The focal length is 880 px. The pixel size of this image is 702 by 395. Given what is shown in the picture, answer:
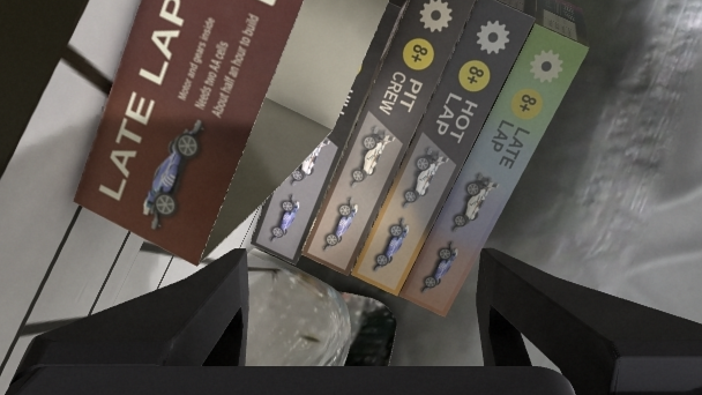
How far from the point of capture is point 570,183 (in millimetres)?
794

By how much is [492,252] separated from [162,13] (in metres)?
0.110

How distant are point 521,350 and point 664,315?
5.0 cm

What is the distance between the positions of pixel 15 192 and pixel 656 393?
0.155 metres

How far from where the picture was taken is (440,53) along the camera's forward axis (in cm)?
58.7

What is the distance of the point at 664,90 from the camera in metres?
0.796

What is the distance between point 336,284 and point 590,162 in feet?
0.880

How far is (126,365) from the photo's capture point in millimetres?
107

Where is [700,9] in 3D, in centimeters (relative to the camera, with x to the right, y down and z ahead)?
(31.7, -17.0, 81.1)

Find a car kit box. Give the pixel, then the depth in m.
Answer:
(176, 139), 0.236 m

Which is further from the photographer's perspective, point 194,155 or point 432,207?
point 432,207

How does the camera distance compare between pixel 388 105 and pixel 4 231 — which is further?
pixel 388 105

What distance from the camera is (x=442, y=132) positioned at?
0.607 meters

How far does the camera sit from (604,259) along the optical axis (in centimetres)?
78.0

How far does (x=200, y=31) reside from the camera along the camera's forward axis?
228 mm

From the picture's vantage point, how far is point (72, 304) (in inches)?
11.55

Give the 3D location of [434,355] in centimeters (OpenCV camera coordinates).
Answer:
(8.0, 15.1, 83.7)

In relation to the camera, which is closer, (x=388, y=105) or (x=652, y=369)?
(x=652, y=369)
